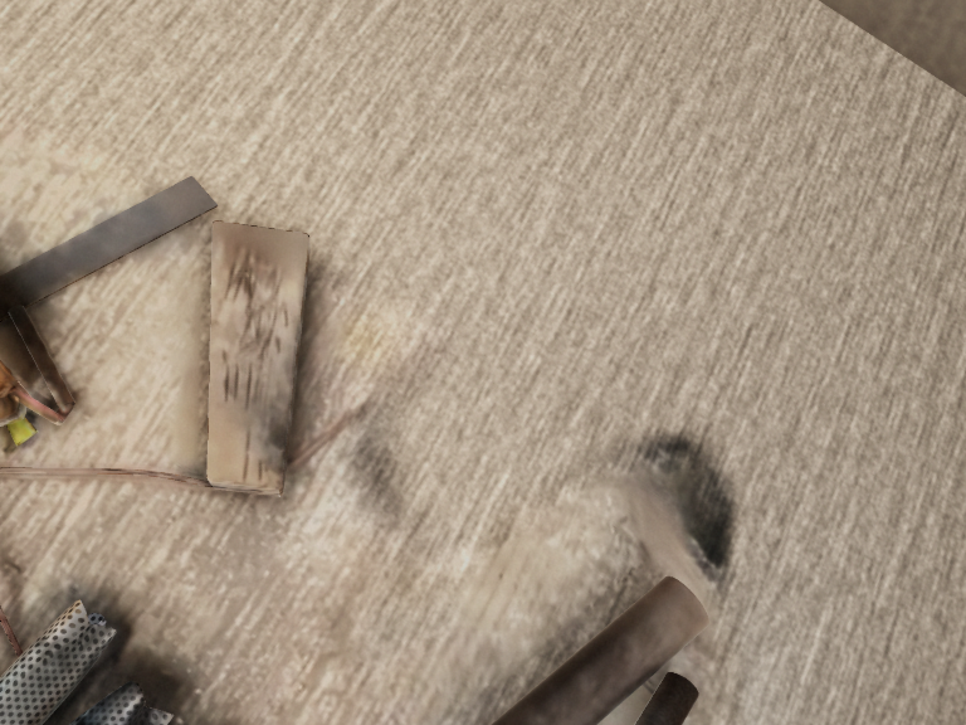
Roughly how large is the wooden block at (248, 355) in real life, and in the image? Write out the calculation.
True size ≈ 19.7 cm
Edge pixels: (234, 490), (262, 226)
Apparent size = √((262 − 234)² + (490 − 226)²) = 265 px
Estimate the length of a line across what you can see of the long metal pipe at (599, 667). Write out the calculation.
True size ≈ 4.4 cm
Edge pixels: (582, 647), (626, 699)
Apparent size = √((626 − 582)² + (699 − 647)²) = 68 px
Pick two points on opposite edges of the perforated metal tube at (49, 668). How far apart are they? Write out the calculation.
True size ≈ 3.8 cm
Edge pixels: (27, 648), (73, 689)
Apparent size = √((73 − 27)² + (689 − 648)²) = 62 px
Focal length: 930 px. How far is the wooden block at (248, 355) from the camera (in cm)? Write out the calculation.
Depth = focal length × true size ÷ apparent size = 930 × 19.7 ÷ 265 = 69.1 cm
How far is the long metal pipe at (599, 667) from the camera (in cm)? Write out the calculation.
Depth = focal length × true size ÷ apparent size = 930 × 4.4 ÷ 68 = 60.2 cm
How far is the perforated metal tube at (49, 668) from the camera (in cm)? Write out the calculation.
Depth = focal length × true size ÷ apparent size = 930 × 3.8 ÷ 62 = 57.0 cm
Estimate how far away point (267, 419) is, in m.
0.65
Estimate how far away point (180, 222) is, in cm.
71.5
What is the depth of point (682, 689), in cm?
64.1
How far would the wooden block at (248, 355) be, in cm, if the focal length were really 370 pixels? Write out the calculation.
Depth = focal length × true size ÷ apparent size = 370 × 19.7 ÷ 265 = 27.5 cm
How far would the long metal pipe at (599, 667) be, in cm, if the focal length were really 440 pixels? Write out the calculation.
Depth = focal length × true size ÷ apparent size = 440 × 4.4 ÷ 68 = 28.5 cm
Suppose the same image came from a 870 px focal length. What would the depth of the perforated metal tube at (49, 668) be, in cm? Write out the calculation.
Depth = focal length × true size ÷ apparent size = 870 × 3.8 ÷ 62 = 53.3 cm
